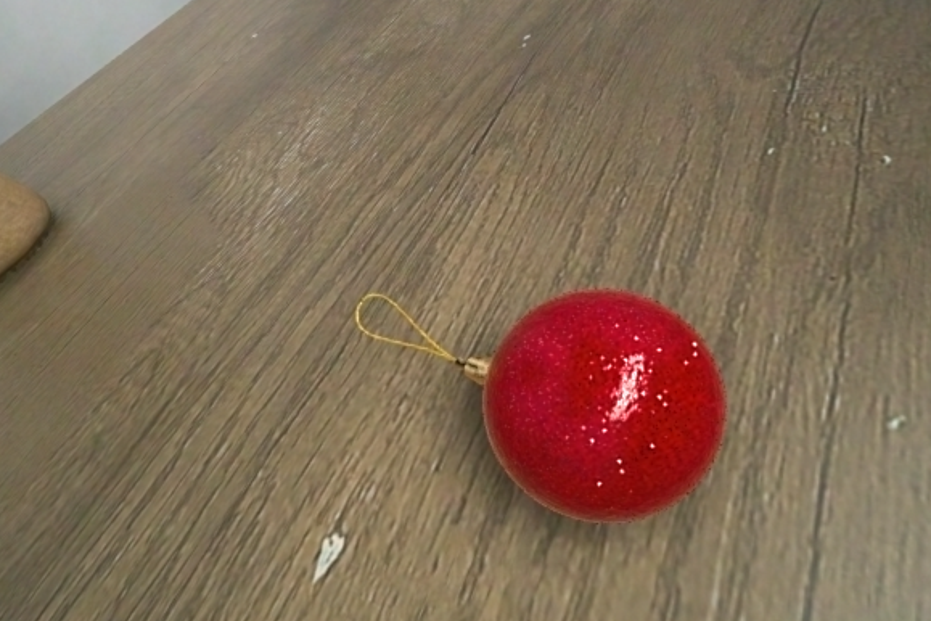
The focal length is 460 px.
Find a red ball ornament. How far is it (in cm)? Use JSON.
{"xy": [632, 374], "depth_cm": 6.9}
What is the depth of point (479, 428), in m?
0.118
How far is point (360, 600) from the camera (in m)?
0.103
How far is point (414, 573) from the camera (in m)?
0.103
